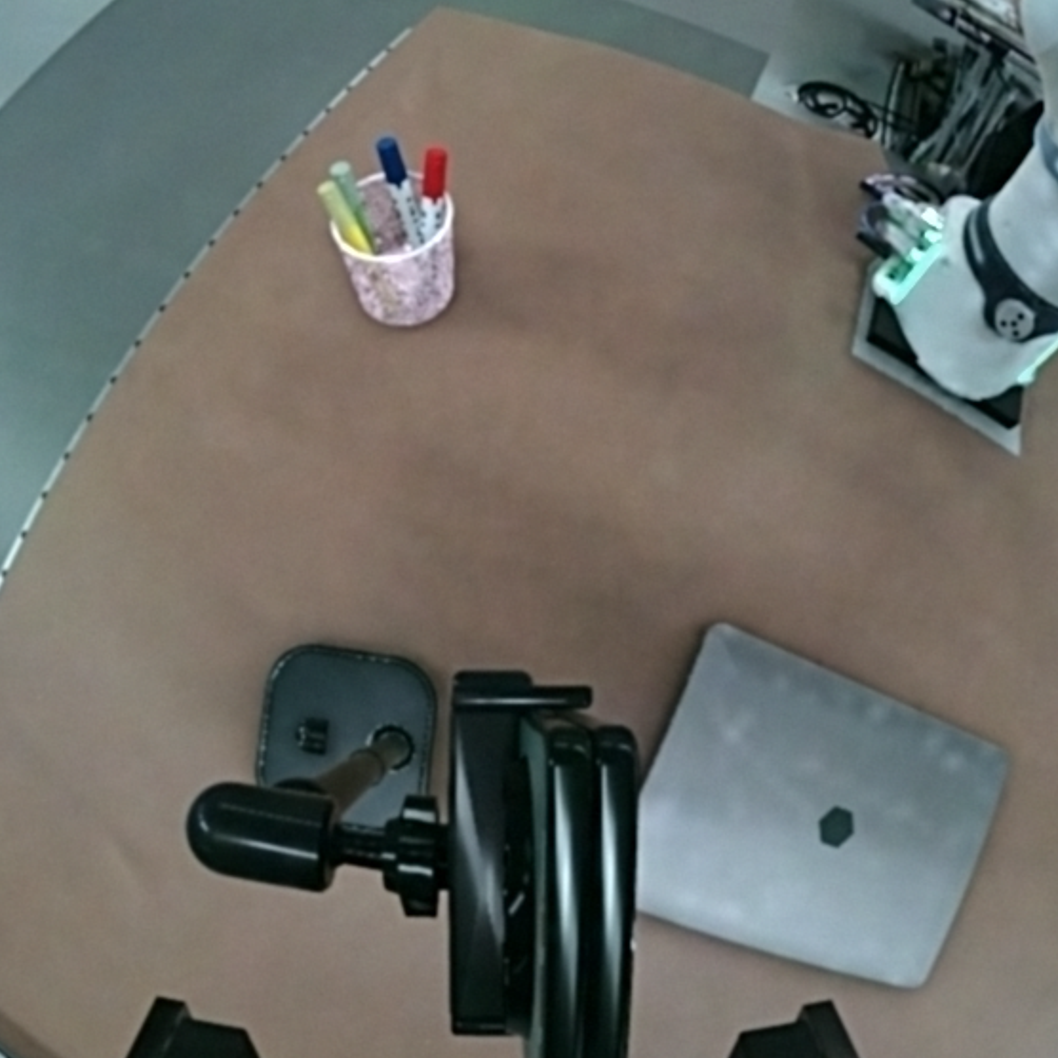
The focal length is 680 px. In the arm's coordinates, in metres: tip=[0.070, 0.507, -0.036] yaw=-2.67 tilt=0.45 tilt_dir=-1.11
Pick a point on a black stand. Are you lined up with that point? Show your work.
Black stand: pixel (362, 802)
Where the gripper would land: (493, 933)
Gap right in the picture ≈ -0.090 m
Gap up in the picture ≈ -0.023 m (measured parallel to the ground, though from here the point appears above the landing spot)
Picture right, in the arm's axes = (cos(yaw), sin(yaw)) = (cos(-2.67), sin(-2.67)) = (-0.891, -0.454)
Picture up, in the arm's axes = (-sin(yaw), cos(yaw)) = (0.454, -0.891)
Move = gap right × picture right + gap up × picture up = -0.090 × (-0.891, -0.454) + (-0.023) × (0.454, -0.891) = (0.070, 0.061) m
New position = tip + move = (0.070, 0.507) + (0.070, 0.061) = (0.140, 0.568) m
Distance to move = √(0.070² + 0.061²) = 0.093 m
Lined up (within 0.02 m)? 0.093 ≥ 0.02, so no
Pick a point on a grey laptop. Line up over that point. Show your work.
Grey laptop: pixel (792, 798)
Where the gripper would land: (493, 933)
Gap right in the picture ≈ 0.214 m
Gap up in the picture ≈ -0.029 m (measured parallel to the ground, though from here the point appears above the landing spot)
Picture right, in the arm's axes = (cos(yaw), sin(yaw)) = (cos(-2.67), sin(-2.67)) = (-0.891, -0.454)
Picture up, in the arm's axes = (-sin(yaw), cos(yaw)) = (0.454, -0.891)
Move = gap right × picture right + gap up × picture up = 0.214 × (-0.891, -0.454) + (-0.029) × (0.454, -0.891) = (-0.204, -0.071) m
New position = tip + move = (0.070, 0.507) + (-0.204, -0.071) = (-0.134, 0.436) m
Distance to move = √((-0.204)² + (-0.071)²) = 0.216 m
Lined up before moving (within 0.02 m)? 0.216 ≥ 0.02, so no
